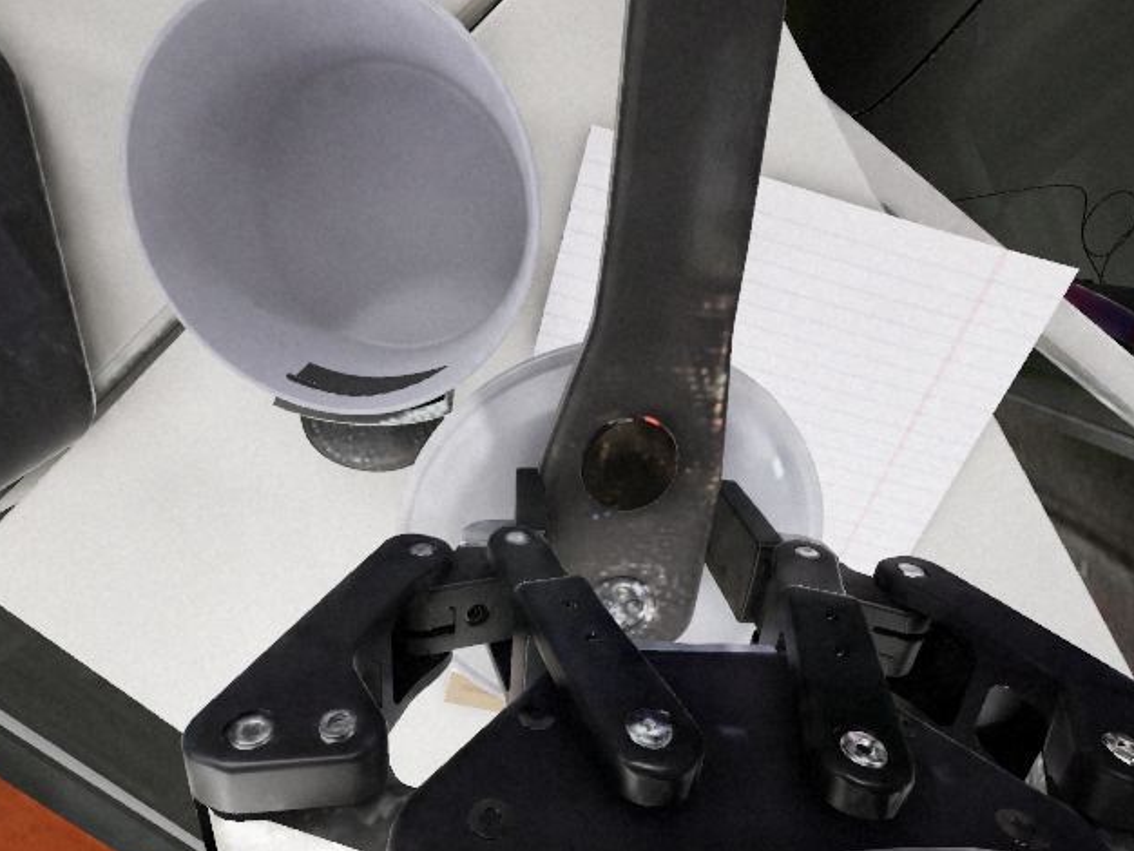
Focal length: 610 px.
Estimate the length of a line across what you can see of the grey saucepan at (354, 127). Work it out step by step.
True size ≈ 11.5 cm
Opposite edges: (127, 210), (501, 75)
Apparent size = √((501 - 127)² + (210 - 75)²) = 398 px
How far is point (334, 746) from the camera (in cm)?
7.3
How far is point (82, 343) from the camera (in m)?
0.27
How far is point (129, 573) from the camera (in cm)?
32.4
